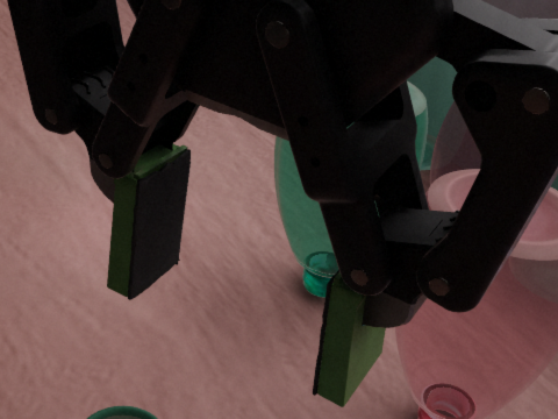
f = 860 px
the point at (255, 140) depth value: 69.0cm
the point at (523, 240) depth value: 35.8cm
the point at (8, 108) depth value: 68.3cm
